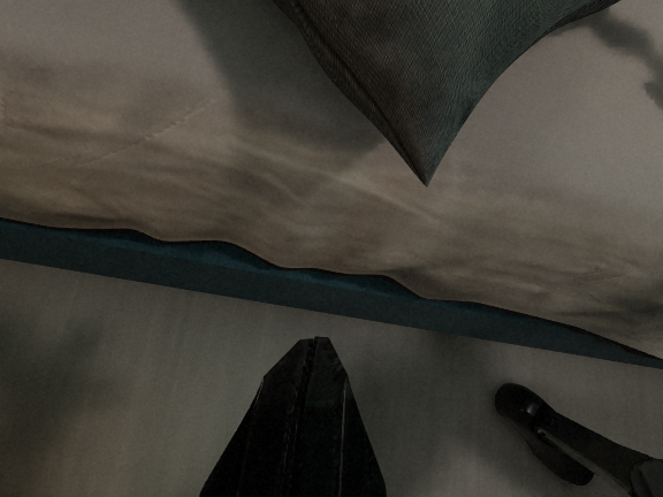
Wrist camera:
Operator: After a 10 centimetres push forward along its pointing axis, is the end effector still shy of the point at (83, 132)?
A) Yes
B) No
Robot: A
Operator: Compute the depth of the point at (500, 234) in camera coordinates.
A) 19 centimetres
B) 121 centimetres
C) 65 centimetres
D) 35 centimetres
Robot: D
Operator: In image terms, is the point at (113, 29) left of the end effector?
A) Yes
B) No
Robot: A
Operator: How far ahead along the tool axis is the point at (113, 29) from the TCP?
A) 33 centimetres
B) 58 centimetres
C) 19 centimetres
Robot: C
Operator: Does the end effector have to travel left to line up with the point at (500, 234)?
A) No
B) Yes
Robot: A
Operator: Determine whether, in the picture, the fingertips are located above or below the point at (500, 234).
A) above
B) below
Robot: B
